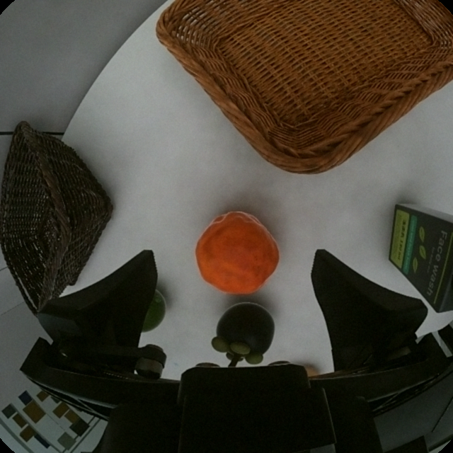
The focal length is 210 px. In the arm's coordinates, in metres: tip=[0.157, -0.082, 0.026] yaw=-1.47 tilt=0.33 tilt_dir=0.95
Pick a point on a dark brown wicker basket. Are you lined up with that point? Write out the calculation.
Dark brown wicker basket: at (83, 190)
Where the gripper would land: (246, 243)
Gap right in the picture: about -0.189 m
Gap up in the picture: about 0.043 m
Picture right, in the arm's axes = (cos(yaw), sin(yaw)) = (cos(-1.47), sin(-1.47)) = (0.101, -0.995)
Picture up, in the arm's axes = (-sin(yaw), cos(yaw)) = (0.995, 0.101)
Move = gap right * picture right + gap up * picture up = -0.189 * (0.101, -0.995) + 0.043 * (0.995, 0.101) = (0.024, 0.192) m
Target = tip + move = (0.157, -0.082) + (0.024, 0.192) = (0.181, 0.110) m
Length of the move = sqrt(0.024^2 + 0.192^2) = 0.193 m
Lined up (within 0.02 m)? 0.193 >= 0.02, so no
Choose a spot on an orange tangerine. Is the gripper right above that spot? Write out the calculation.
Orange tangerine: at (222, 250)
Where the gripper would land: (246, 243)
Gap right in the picture: about -0.017 m
Gap up in the picture: about -0.005 m
Picture right, in the arm's axes = (cos(yaw), sin(yaw)) = (cos(-1.47), sin(-1.47)) = (0.101, -0.995)
Picture up, in the arm's axes = (-sin(yaw), cos(yaw)) = (0.995, 0.101)
Move = gap right * picture right + gap up * picture up = -0.017 * (0.101, -0.995) + (-0.005) * (0.995, 0.101) = (-0.007, 0.016) m
Target = tip + move = (0.157, -0.082) + (-0.007, 0.016) = (0.150, -0.066) m
Length of the move = sqrt((-0.007)^2 + 0.016^2) = 0.017 m
Lined up (within 0.02 m)? 0.017 < 0.02, so yes
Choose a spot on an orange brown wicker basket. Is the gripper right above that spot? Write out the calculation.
Orange brown wicker basket: at (325, 149)
Where the gripper would land: (246, 243)
Gap right in the picture: about 0.052 m
Gap up in the picture: about 0.067 m
Picture right, in the arm's axes = (cos(yaw), sin(yaw)) = (cos(-1.47), sin(-1.47)) = (0.101, -0.995)
Picture up, in the arm's axes = (-sin(yaw), cos(yaw)) = (0.995, 0.101)
Move = gap right * picture right + gap up * picture up = 0.052 * (0.101, -0.995) + 0.067 * (0.995, 0.101) = (0.072, -0.045) m
Target = tip + move = (0.157, -0.082) + (0.072, -0.045) = (0.229, -0.127) m
Length of the move = sqrt(0.072^2 + (-0.045)^2) = 0.085 m
Lined up (within 0.02 m)? 0.085 >= 0.02, so no
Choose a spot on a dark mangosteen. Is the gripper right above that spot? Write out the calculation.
Dark mangosteen: at (241, 342)
Where the gripper would land: (246, 243)
Gap right in the picture: about -0.002 m
Gap up in the picture: about -0.098 m
Picture right, in the arm's axes = (cos(yaw), sin(yaw)) = (cos(-1.47), sin(-1.47)) = (0.101, -0.995)
Picture up, in the arm's axes = (-sin(yaw), cos(yaw)) = (0.995, 0.101)
Move = gap right * picture right + gap up * picture up = -0.002 * (0.101, -0.995) + (-0.098) * (0.995, 0.101) = (-0.098, -0.008) m
Target = tip + move = (0.157, -0.082) + (-0.098, -0.008) = (0.059, -0.090) m
Length of the move = sqrt((-0.098)^2 + (-0.008)^2) = 0.098 m
Lined up (within 0.02 m)? 0.098 >= 0.02, so no
